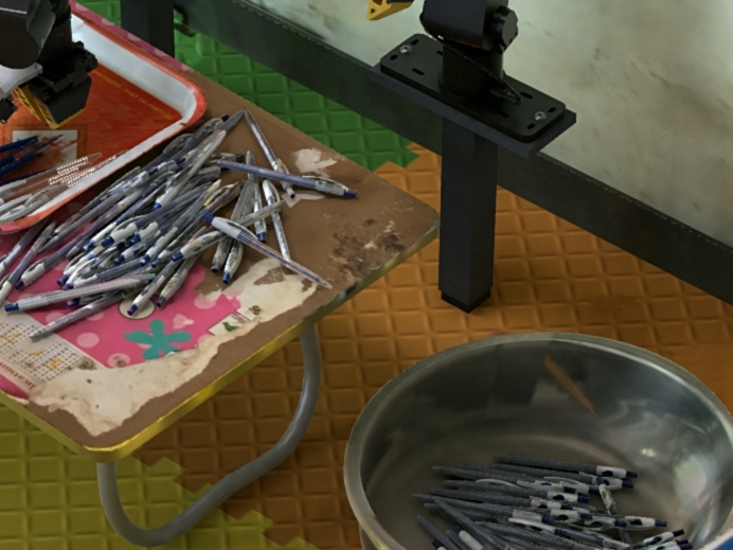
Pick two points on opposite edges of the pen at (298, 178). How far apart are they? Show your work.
Real size ≈ 14.3 cm
Edge pixels: (218, 160), (356, 192)
Size in pixels = √((356 − 218)² + (192 − 160)²) = 142 px
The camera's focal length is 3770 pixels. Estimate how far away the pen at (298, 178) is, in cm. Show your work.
Distance = focal length × real size / size in pixels = 3770 × 14.3 / 142 = 379.7 cm
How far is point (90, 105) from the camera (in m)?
3.907
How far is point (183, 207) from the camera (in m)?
3.760
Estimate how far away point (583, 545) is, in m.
3.723
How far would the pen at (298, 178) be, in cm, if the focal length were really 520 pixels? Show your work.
Distance = focal length × real size / size in pixels = 520 × 14.3 / 142 = 52.4 cm
